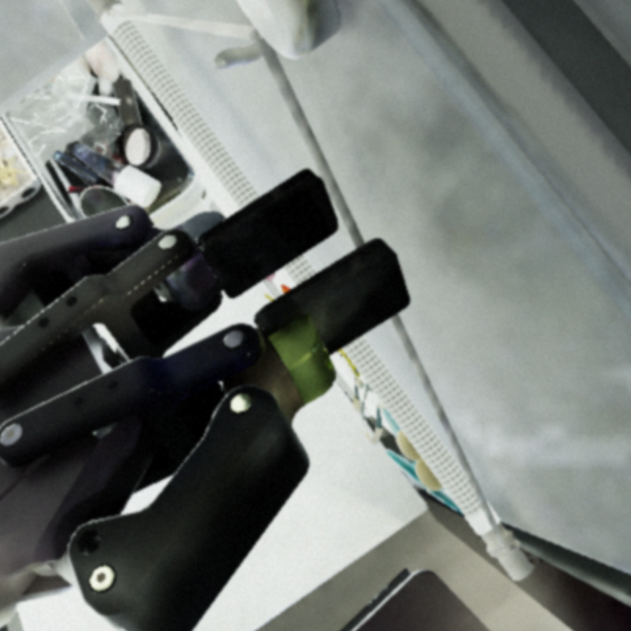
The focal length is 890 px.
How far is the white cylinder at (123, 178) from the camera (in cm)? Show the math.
Actual size: about 10.8 cm
Edges: (73, 149), (156, 197)
Apparent size = sqrt((156 - 73)^2 + (197 - 149)^2) = 96 px
Distance = focal length * actual size / apparent size = 890 * 10.8 / 96 = 100.1 cm
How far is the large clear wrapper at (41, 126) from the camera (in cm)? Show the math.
Actual size: about 5.4 cm
Edges: (25, 139), (64, 109)
Apparent size = sqrt((64 - 25)^2 + (139 - 109)^2) = 49 px
Distance = focal length * actual size / apparent size = 890 * 5.4 / 49 = 98.1 cm
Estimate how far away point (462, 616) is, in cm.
97.5
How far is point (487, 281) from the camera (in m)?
0.187
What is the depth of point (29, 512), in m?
0.204
